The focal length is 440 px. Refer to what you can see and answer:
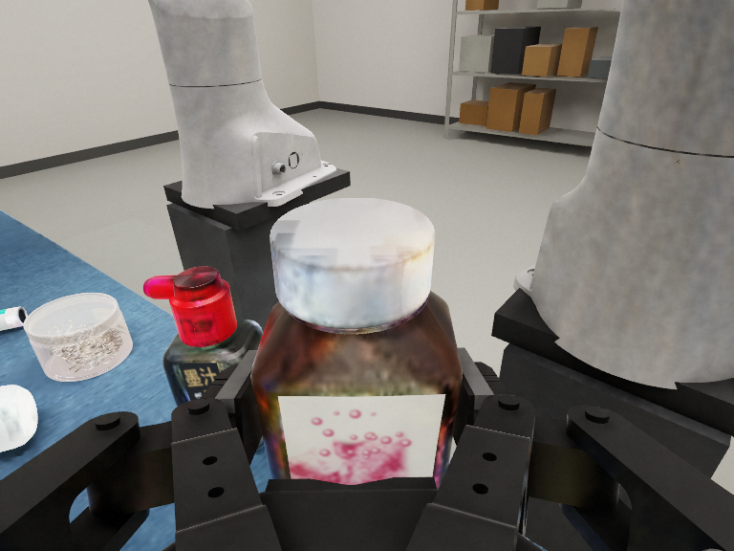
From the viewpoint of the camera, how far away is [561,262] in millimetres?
315

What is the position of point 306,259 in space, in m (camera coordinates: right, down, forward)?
(-0.014, -0.004, 0.099)

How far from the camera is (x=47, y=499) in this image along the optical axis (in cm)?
7.6

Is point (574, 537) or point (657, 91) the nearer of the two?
point (657, 91)

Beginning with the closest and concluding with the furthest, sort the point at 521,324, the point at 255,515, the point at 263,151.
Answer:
the point at 255,515
the point at 521,324
the point at 263,151

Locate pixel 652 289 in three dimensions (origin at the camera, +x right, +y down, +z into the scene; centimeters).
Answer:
(16.9, 0.8, 26.2)

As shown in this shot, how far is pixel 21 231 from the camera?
1.781 feet

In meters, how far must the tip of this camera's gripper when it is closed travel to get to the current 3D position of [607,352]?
0.211

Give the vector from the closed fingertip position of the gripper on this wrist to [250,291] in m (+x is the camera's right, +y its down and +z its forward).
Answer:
(-0.154, -0.013, 0.452)

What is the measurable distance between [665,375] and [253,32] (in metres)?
0.526

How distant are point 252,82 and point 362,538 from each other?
54.6cm

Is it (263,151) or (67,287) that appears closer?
(67,287)

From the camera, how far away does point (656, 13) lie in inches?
8.68

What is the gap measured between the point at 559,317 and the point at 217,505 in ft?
0.966

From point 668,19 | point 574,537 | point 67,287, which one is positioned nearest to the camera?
point 668,19

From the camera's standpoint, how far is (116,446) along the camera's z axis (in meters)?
0.093

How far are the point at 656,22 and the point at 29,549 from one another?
0.993 ft

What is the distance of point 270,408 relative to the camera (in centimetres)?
11.9

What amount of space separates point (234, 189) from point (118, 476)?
1.604 ft

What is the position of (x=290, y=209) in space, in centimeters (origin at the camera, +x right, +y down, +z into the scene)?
(-10.2, -8.8, 58.9)

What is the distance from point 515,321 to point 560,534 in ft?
0.654

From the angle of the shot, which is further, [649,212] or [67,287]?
[67,287]

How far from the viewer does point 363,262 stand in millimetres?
98

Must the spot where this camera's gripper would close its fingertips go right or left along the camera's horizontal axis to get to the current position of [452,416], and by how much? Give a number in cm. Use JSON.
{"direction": "right", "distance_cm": 2.7}

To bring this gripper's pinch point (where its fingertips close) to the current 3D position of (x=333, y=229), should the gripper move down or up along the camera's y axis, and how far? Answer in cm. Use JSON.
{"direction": "up", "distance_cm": 4.6}

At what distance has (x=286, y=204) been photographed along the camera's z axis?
0.581m

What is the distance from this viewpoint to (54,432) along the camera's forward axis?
0.902 feet
